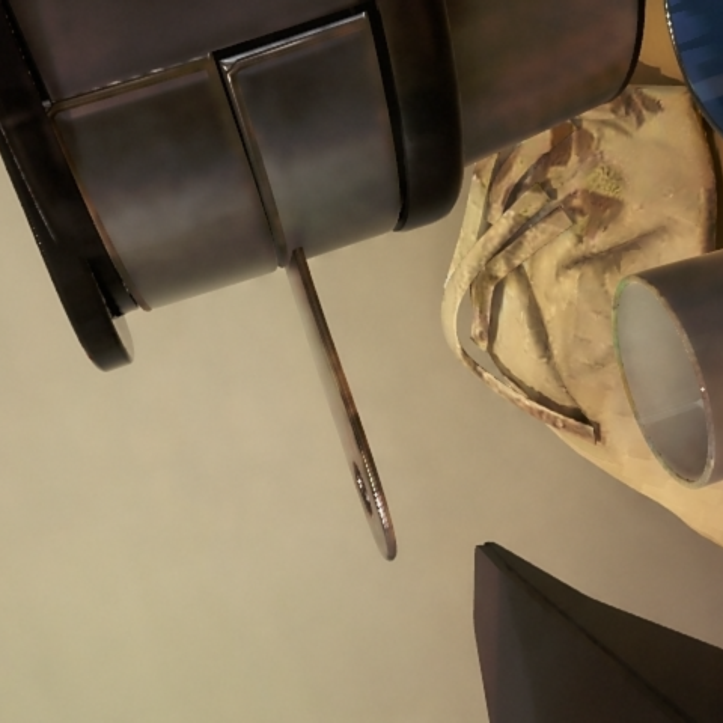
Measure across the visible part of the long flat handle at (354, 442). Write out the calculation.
Physical span ≈ 5.4 cm
Edge pixels: (292, 256), (393, 560)
Apparent span = √((393 − 292)² + (560 − 256)²) = 320 px
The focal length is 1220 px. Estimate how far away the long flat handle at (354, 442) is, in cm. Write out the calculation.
Distance from the camera = focal length × physical span ÷ apparent span = 1220 × 5.4 ÷ 320 = 20.6 cm
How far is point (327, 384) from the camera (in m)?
0.22
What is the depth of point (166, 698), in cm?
97.5
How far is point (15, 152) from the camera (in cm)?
17.7
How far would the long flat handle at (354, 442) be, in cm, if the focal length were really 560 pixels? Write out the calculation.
Distance from the camera = focal length × physical span ÷ apparent span = 560 × 5.4 ÷ 320 = 9.4 cm
